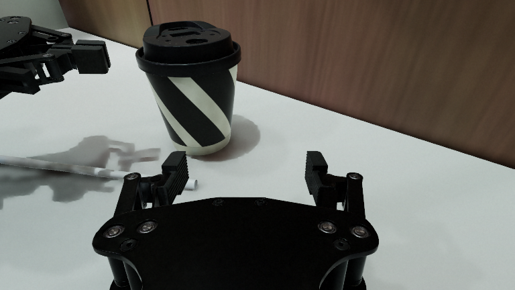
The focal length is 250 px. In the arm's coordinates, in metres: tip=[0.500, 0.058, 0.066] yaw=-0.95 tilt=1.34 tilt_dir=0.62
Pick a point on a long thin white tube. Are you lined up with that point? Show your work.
Long thin white tube: pixel (31, 162)
Where the gripper would land, going straight down: (246, 230)
Offset right in the picture ≈ -0.196 m
Offset up in the picture ≈ 0.061 m
Picture right, in the arm's axes = (cos(yaw), sin(yaw)) = (cos(-0.95), sin(-0.95)) = (0.582, -0.813)
Picture up, in the arm's axes = (-sin(yaw), cos(yaw)) = (0.813, 0.582)
Move = offset right * picture right + offset up * picture up = -0.196 * (0.582, -0.813) + 0.061 * (0.813, 0.582) = (-0.064, 0.195) m
New position = tip + move = (0.500, 0.058) + (-0.064, 0.195) = (0.436, 0.253) m
Distance to move = sqrt((-0.064)^2 + 0.195^2) = 0.205 m
Lined up (within 0.02 m)? 0.205 >= 0.02, so no
